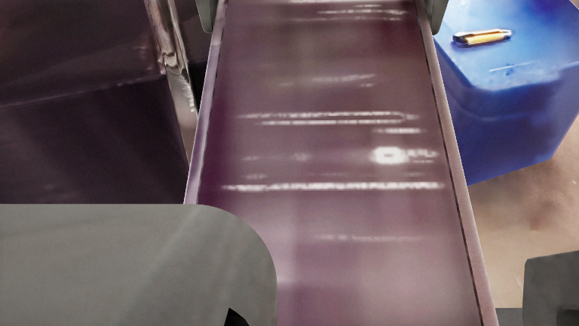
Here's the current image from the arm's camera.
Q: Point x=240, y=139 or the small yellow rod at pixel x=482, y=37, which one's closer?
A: The nearer to the camera, of the small yellow rod at pixel x=482, y=37 and point x=240, y=139, is point x=240, y=139.
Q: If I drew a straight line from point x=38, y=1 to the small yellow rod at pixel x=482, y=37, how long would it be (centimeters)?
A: The 3D distance between point x=38, y=1 and the small yellow rod at pixel x=482, y=37 comes to 129.8 cm.
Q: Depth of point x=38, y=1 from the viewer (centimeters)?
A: Point x=38, y=1 lies at roughly 31.0 cm from the camera.
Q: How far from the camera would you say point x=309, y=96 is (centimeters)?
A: Looking through the camera, point x=309, y=96 is about 18.2 cm away.
